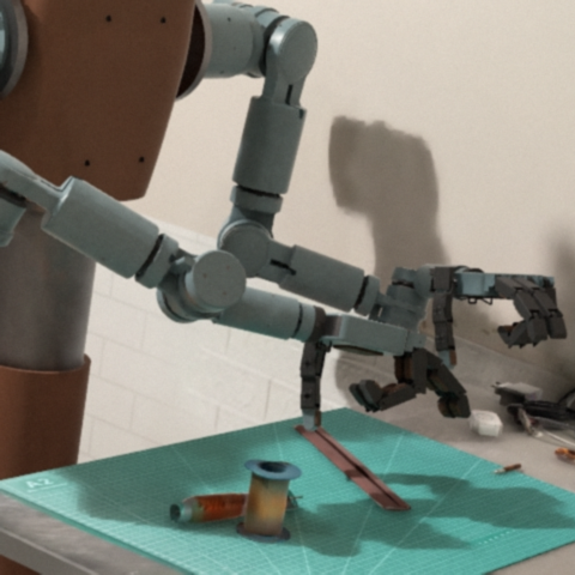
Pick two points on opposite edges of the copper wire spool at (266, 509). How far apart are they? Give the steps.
Actual span: about 8.6 cm
Edges: (262, 542), (274, 461)
Span in the image = sqrt((274 - 262)^2 + (542 - 461)^2) = 82 px
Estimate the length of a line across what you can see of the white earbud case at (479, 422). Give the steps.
Actual span: about 4.9 cm
Edges: (467, 421), (503, 426)
Span in the image = sqrt((503 - 467)^2 + (426 - 421)^2) = 36 px
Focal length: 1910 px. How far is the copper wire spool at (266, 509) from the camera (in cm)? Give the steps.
Depth = focal length * actual span / span in the image = 1910 * 8.6 / 82 = 200.3 cm
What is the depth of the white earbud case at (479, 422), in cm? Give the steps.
Depth = focal length * actual span / span in the image = 1910 * 4.9 / 36 = 260.0 cm
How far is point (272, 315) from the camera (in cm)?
209.1
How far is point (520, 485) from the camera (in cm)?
231.8
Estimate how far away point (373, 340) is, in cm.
211.4
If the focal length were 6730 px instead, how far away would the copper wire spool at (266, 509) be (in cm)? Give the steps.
Depth = focal length * actual span / span in the image = 6730 * 8.6 / 82 = 705.8 cm
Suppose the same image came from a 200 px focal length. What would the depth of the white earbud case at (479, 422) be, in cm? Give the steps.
Depth = focal length * actual span / span in the image = 200 * 4.9 / 36 = 27.2 cm
